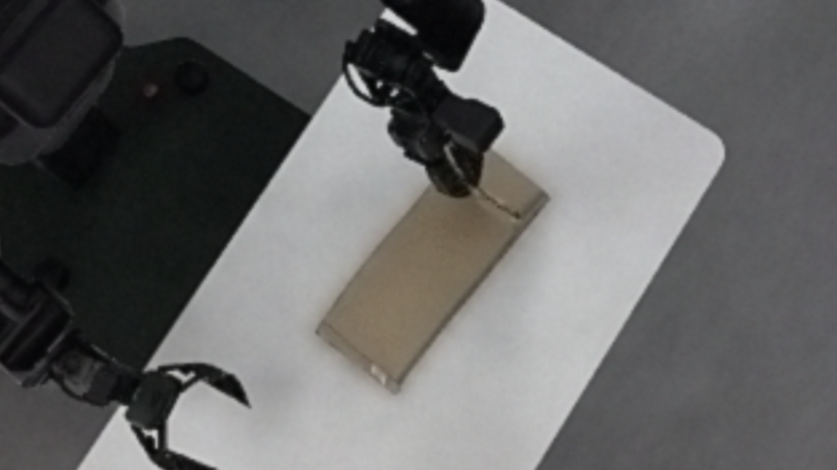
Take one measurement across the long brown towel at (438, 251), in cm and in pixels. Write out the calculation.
Real size ≈ 39.2 cm
Endpoints: (353, 361), (508, 162)
Apparent size = √((508 - 353)² + (361 - 162)²) = 252 px
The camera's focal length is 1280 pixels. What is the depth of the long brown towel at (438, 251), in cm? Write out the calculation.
Depth = focal length · real size / apparent size = 1280 · 39.2 / 252 = 199.1 cm
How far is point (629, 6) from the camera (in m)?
2.926
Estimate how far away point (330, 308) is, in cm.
200.2
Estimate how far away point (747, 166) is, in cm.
288.7
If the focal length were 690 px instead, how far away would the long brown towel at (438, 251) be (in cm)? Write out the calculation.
Depth = focal length · real size / apparent size = 690 · 39.2 / 252 = 107.3 cm
